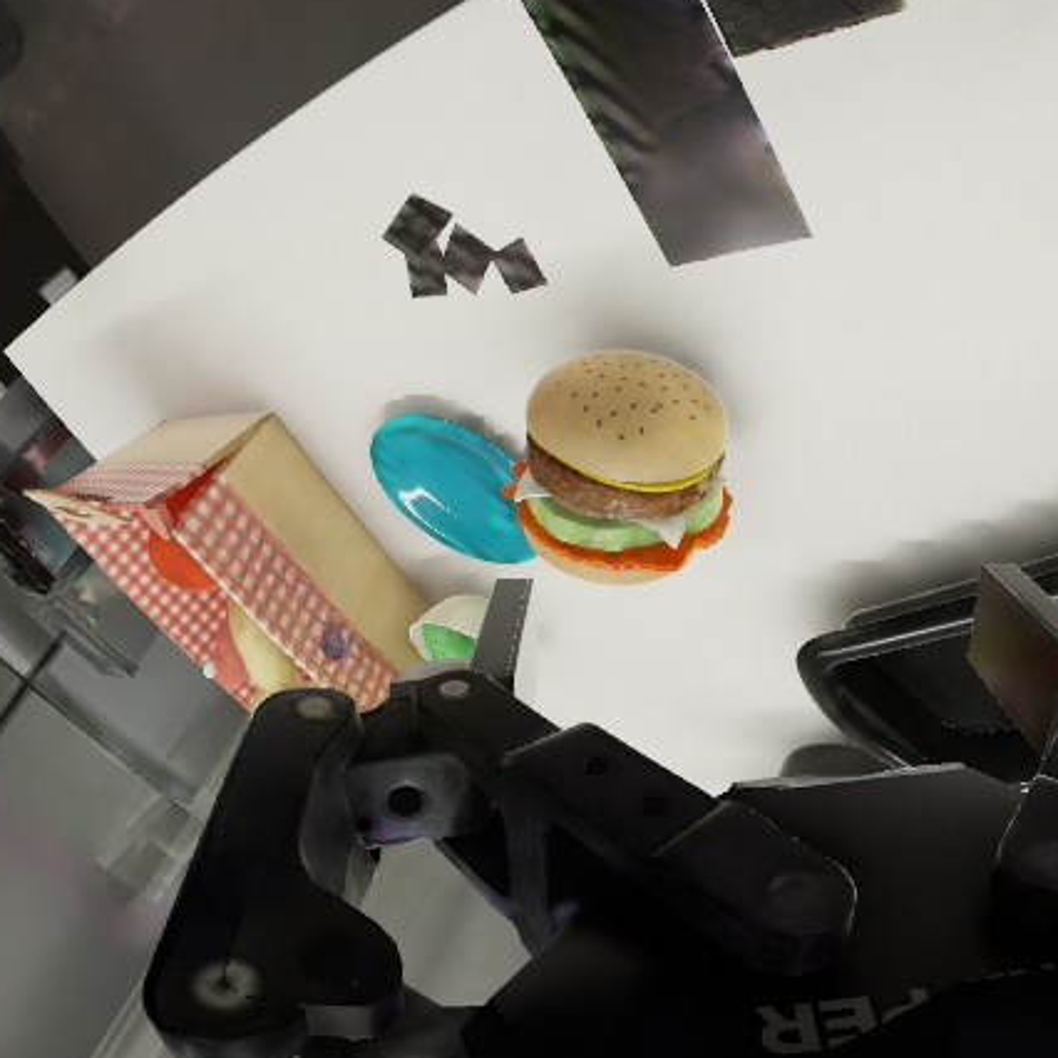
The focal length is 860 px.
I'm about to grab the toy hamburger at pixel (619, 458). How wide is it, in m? The real width of the toy hamburger at pixel (619, 458) is roughly 0.076 m.
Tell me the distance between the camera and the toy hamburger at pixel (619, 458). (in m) From where the picture was taken, the toy hamburger at pixel (619, 458) is about 0.258 m away.
